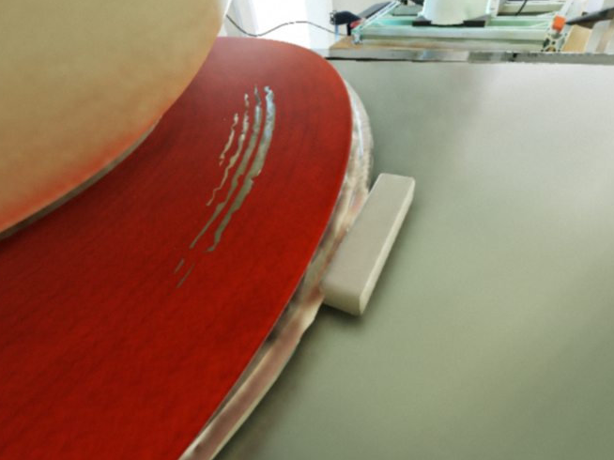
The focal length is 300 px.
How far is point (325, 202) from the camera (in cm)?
7.8
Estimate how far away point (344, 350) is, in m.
0.070
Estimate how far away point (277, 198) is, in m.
0.085
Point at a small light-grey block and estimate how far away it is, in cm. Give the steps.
Position in the image: (386, 215)
Edges: (347, 231), (390, 250)
Span in pixels = sqrt((390 - 347)^2 + (250 - 231)^2) = 47 px
Real span ≈ 1.3 cm
Distance from the camera = focal length * real span / span in pixels = 300 * 1.3 / 47 = 8.3 cm
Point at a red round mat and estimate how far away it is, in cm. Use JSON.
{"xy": [29, 365], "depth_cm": 6.5}
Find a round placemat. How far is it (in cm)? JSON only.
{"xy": [266, 144], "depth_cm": 10.8}
